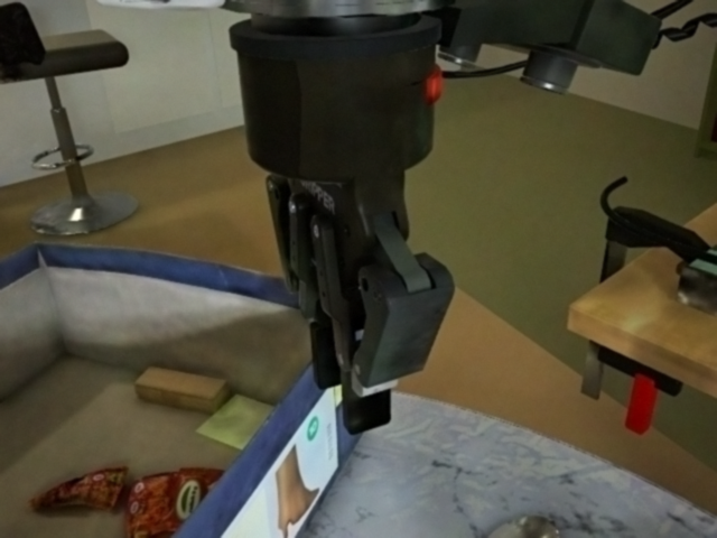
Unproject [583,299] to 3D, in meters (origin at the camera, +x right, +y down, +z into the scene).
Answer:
(0.191, 0.026, 0.585)

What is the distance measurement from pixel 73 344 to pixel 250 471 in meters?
0.345

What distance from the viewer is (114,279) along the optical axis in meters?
0.588

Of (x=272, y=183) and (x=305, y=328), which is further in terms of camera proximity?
(x=305, y=328)

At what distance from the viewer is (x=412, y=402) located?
0.567 m

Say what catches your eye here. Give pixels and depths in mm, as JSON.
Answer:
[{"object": "wooden block", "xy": [148, 382], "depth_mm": 574}, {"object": "red sachet", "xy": [112, 479], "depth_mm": 493}, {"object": "red packet", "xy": [141, 495], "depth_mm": 476}]

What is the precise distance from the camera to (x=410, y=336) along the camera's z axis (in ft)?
0.829

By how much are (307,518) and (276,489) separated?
7.0 cm

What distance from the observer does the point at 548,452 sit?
0.511 metres

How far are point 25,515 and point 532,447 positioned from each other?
1.199ft

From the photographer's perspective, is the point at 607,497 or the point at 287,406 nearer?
the point at 287,406

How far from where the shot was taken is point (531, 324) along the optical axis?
6.289ft

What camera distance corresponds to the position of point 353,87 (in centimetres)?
22.8

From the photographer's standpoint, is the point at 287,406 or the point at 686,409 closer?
the point at 287,406

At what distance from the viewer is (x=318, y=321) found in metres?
0.328

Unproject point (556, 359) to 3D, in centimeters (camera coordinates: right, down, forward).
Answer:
(51.1, 23.3, 177.5)

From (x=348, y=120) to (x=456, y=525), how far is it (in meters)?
0.321

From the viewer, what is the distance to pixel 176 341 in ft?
1.928
